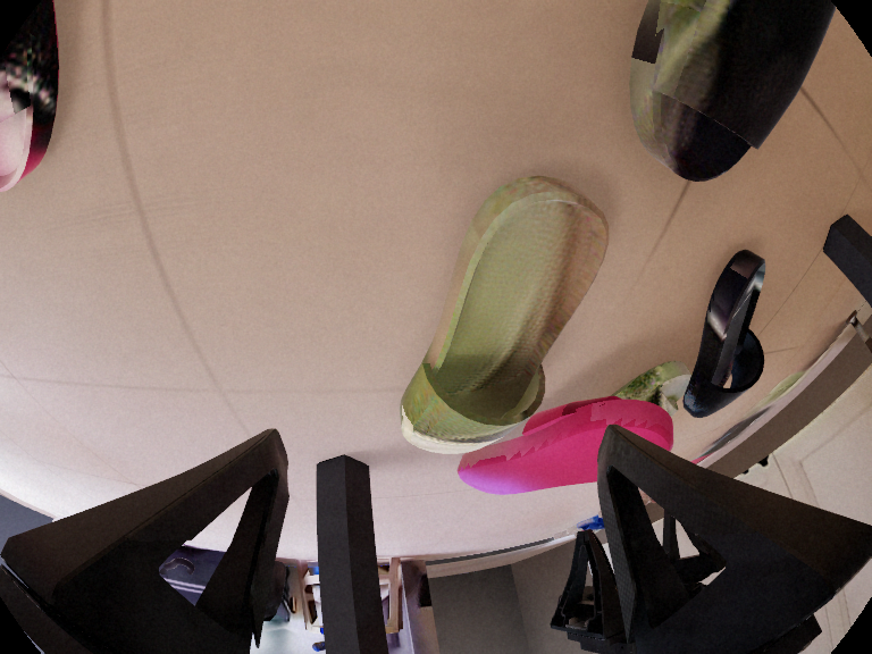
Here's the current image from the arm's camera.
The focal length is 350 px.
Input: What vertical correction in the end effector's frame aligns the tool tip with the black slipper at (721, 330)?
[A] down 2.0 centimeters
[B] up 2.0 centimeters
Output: A
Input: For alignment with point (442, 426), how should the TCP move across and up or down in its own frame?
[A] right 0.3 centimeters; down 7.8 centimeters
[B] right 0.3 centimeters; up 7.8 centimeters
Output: A
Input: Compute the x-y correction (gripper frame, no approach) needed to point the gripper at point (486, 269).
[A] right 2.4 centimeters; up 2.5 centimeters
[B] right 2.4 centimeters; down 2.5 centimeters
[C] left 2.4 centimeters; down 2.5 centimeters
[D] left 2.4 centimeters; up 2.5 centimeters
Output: A
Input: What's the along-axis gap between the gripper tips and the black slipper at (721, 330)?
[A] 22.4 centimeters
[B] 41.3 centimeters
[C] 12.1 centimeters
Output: C
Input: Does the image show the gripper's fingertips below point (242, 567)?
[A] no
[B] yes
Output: A
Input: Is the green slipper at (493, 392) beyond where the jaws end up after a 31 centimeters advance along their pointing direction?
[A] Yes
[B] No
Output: B
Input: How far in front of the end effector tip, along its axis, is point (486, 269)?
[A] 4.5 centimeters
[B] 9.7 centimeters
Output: B
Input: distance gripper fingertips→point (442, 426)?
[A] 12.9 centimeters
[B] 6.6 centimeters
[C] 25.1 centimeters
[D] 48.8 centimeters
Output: A
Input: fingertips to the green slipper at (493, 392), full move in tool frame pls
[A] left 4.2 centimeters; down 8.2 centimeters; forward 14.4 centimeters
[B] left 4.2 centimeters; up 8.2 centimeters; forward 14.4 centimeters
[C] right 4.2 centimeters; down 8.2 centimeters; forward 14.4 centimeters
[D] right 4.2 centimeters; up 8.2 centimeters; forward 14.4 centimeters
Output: C
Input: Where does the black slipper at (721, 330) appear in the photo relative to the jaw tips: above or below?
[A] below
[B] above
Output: B
